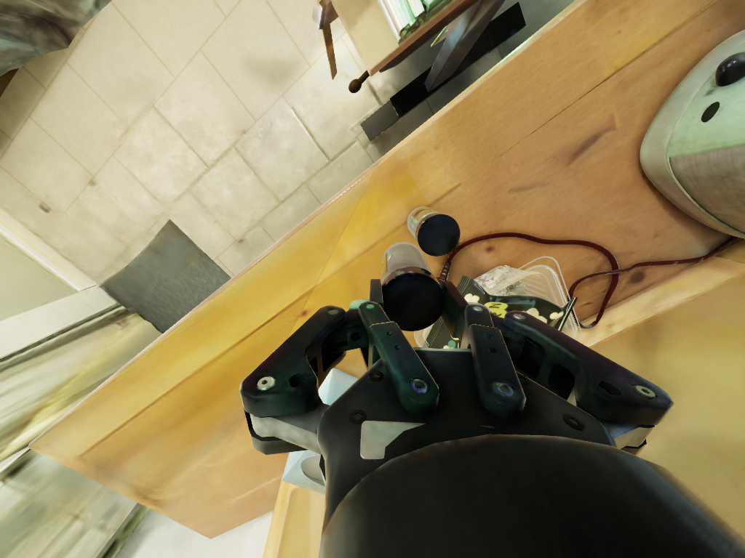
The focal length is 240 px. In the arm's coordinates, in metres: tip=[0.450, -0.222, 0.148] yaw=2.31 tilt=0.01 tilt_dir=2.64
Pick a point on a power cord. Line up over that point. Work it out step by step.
Power cord: at (610, 290)
Going straight down, the gripper lands at: (398, 259)
Error right in the picture ~ 0.340 m
Error up in the picture ~ -0.068 m
Picture right, in the arm's axes = (cos(yaw), sin(yaw)) = (cos(2.31), sin(2.31)) = (-0.674, 0.739)
Picture up, in the arm's axes = (-sin(yaw), cos(yaw)) = (-0.739, -0.674)
Move = error right * picture right + error up * picture up = 0.340 * (-0.674, 0.739) + (-0.068) * (-0.739, -0.674) = (-0.179, 0.297) m
Target = tip + move = (0.450, -0.222) + (-0.179, 0.297) = (0.271, 0.075) m
Length of the move = sqrt((-0.179)**2 + 0.297**2) = 0.347 m
Lined up to begin with (within 0.02 m)? 0.347 >= 0.02, so no
